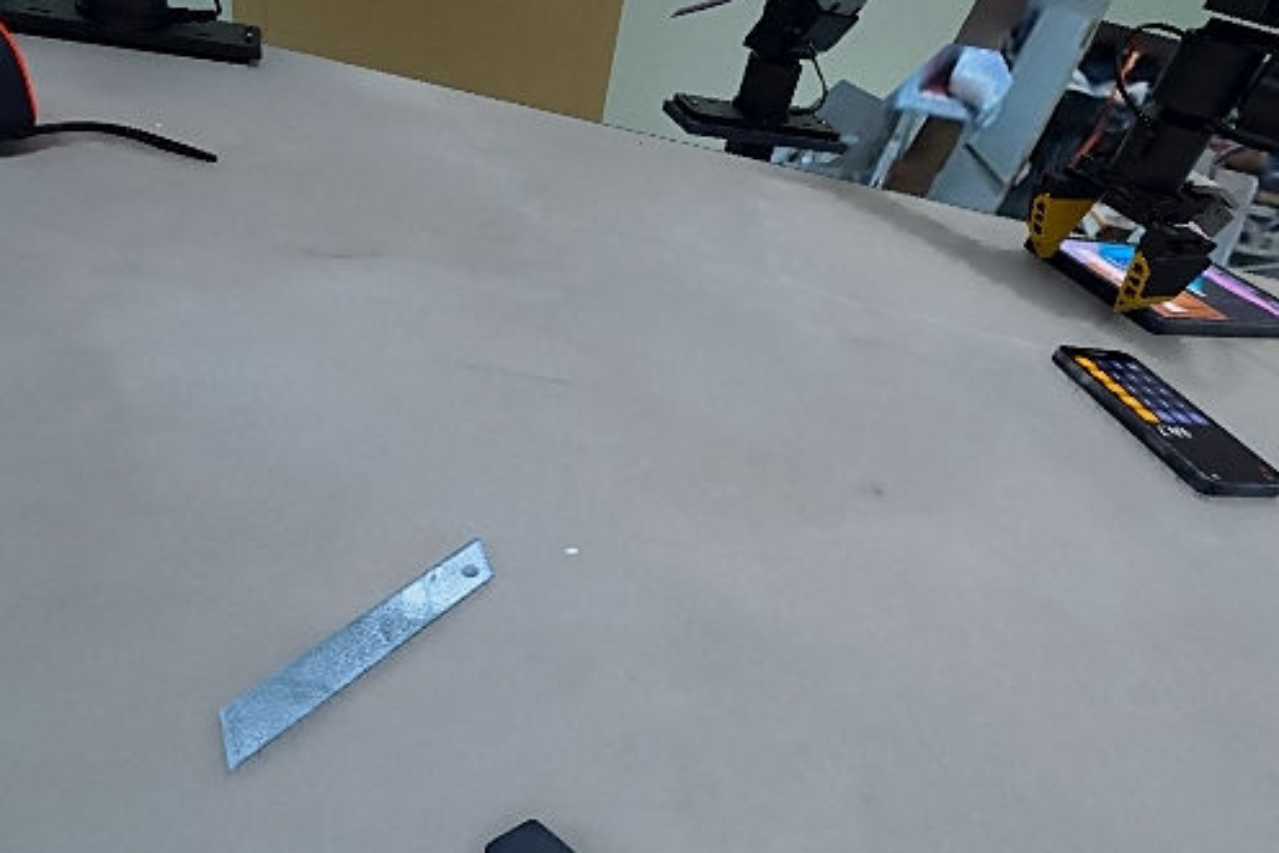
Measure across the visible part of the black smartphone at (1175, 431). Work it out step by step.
Physical size ≈ 15.5 cm
Edges: (1066, 345), (1257, 497)
Apparent size = √((1257 - 1066)² + (497 - 345)²) = 244 px
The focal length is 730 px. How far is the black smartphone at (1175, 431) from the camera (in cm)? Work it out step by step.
Depth = focal length · physical size / apparent size = 730 · 15.5 / 244 = 46.4 cm
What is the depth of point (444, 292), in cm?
42.0
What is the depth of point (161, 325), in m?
0.340
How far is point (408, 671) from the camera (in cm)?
23.6
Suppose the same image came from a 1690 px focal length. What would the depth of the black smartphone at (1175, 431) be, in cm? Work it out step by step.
Depth = focal length · physical size / apparent size = 1690 · 15.5 / 244 = 107.4 cm
